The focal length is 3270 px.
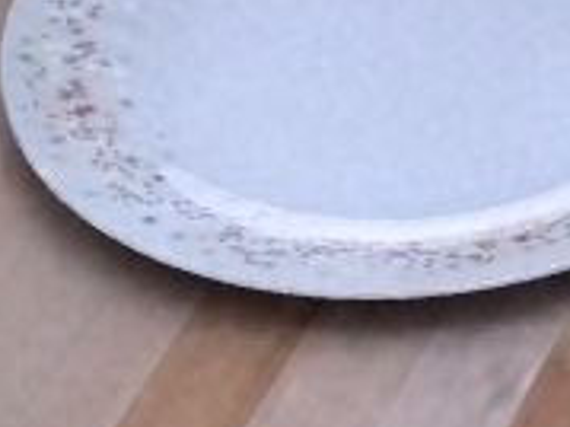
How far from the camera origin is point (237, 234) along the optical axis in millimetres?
926

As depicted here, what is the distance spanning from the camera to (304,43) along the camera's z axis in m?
1.007

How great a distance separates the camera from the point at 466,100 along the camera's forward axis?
38.42 inches

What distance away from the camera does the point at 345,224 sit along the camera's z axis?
36.79 inches

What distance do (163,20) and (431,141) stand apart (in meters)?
0.106

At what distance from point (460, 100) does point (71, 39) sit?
0.403ft

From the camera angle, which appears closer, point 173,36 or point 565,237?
point 565,237

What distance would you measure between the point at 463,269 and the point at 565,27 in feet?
0.415

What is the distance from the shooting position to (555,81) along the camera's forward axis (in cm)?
97.8

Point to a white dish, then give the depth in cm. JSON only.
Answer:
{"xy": [552, 84], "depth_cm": 97.7}

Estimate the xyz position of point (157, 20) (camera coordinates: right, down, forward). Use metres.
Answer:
(-0.040, -0.060, 1.019)

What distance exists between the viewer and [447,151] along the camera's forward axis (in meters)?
0.959

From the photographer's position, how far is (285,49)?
39.58 inches

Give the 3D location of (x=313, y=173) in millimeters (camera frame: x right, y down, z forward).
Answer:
(8, -12, 959)

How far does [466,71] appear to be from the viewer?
0.986 meters

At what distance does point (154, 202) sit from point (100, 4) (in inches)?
3.98

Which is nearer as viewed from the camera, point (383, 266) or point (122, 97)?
point (383, 266)
